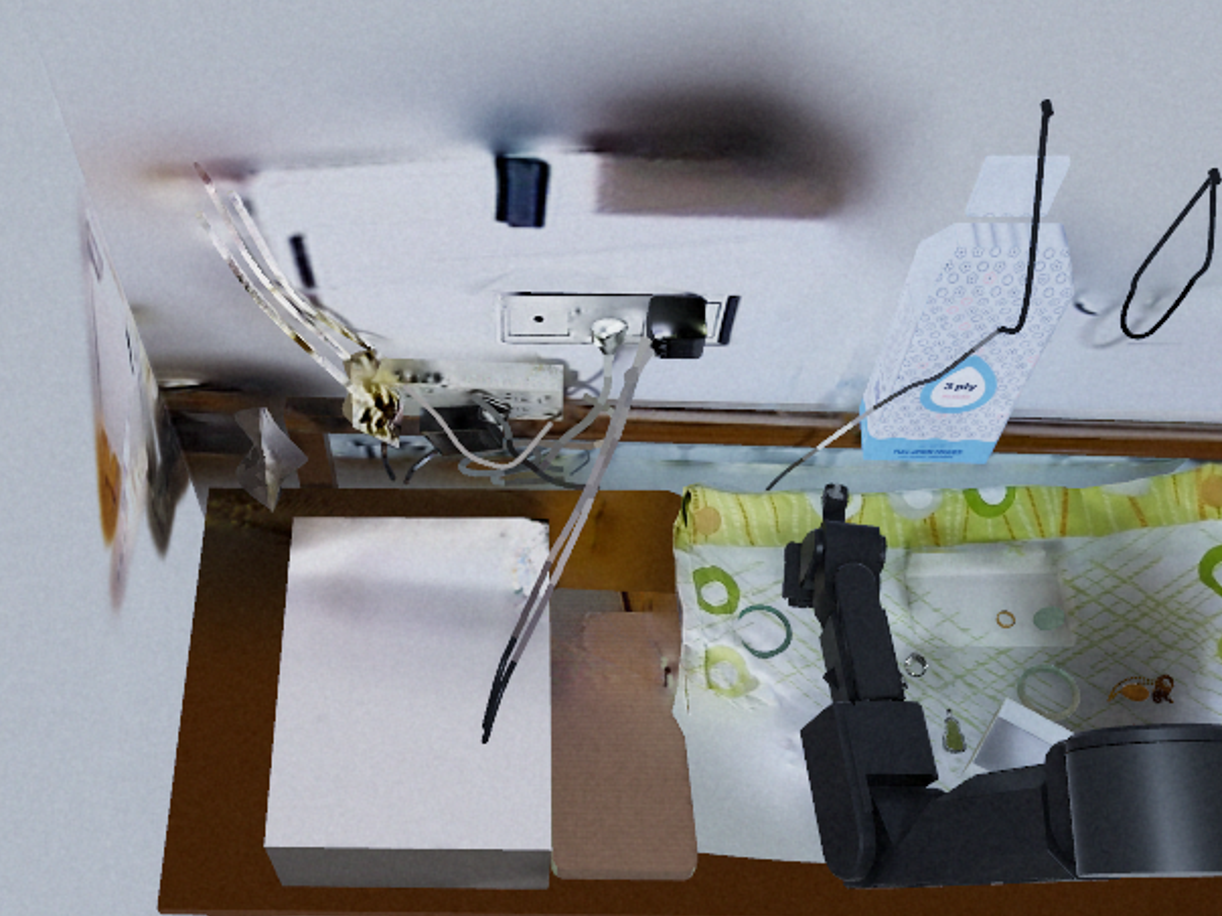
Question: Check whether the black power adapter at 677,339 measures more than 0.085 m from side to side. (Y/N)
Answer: N

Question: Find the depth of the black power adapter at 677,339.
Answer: approx. 1.61 m

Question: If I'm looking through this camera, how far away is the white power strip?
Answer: approx. 1.71 m

